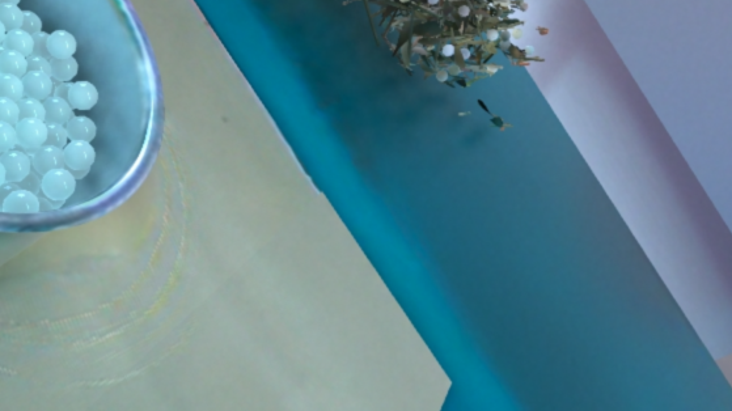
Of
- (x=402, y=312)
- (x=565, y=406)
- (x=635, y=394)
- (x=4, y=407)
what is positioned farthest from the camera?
(x=635, y=394)

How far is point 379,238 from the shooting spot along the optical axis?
460mm

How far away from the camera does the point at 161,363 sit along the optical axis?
26.8 cm

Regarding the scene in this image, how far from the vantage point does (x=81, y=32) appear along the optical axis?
0.245 metres

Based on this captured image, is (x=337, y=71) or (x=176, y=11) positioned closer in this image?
(x=176, y=11)

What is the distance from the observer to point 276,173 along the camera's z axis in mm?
387

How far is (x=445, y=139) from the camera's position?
63.5cm

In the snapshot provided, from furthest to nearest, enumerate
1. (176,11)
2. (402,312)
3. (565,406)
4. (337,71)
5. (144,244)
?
(565,406), (337,71), (402,312), (176,11), (144,244)

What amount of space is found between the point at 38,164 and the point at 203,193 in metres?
0.118

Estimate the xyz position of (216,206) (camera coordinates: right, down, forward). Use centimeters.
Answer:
(-6.5, 0.0, 33.5)

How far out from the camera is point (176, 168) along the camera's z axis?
0.324 m

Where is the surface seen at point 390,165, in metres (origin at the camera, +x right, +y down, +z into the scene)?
(0.017, -0.027, 0.524)

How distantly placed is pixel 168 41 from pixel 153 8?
19 millimetres

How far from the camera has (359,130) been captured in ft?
1.674

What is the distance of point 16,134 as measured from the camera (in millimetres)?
215

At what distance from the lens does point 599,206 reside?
3.139ft

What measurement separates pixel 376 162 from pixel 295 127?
0.082 meters

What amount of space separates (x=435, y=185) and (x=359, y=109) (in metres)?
0.087

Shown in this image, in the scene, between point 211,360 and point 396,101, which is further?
point 396,101

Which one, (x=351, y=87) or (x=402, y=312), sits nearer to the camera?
(x=402, y=312)

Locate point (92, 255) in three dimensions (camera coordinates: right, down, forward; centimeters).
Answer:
(-9.6, 1.8, 26.5)

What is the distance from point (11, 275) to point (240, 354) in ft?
0.324

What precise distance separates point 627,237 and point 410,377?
2.224 feet
